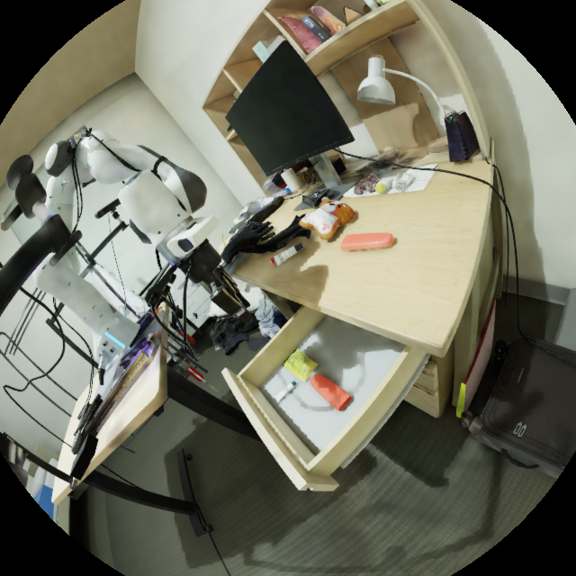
Length of the straight line joining the spot at 412,417 and the spot at 225,297? Give it in centimetres. Answer: Approximately 88.0 cm.
delta depth the computer monitor at 286,131 vs the white desk lamp at 380,88? Give it in centimetres. Answer: Approximately 19.2 cm.
Is the spot at 412,417 nearer to the camera than the black suitcase at 508,404, or the other way round? Answer: The black suitcase at 508,404.
What is the distance between the computer monitor at 286,131 and the black suitcase at 508,404, measured point to point? Give it in centimetres. Answer: Approximately 111.7 cm.
i need the depth for the spot at 397,494
Give it in centimetres. Answer: Approximately 52.5 cm.
